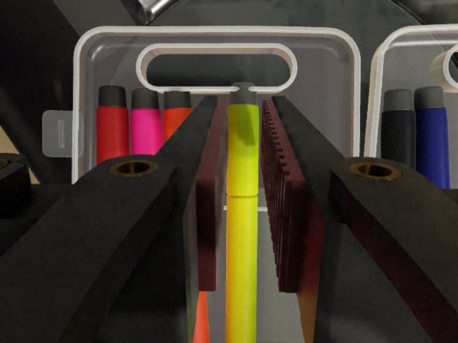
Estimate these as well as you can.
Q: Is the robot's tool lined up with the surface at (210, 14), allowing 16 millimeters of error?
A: nope
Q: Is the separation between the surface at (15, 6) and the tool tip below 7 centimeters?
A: nope
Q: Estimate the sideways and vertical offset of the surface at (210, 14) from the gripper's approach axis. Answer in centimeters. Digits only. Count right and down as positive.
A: [-1, -4]
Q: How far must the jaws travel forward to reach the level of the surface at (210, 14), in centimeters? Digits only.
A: 4
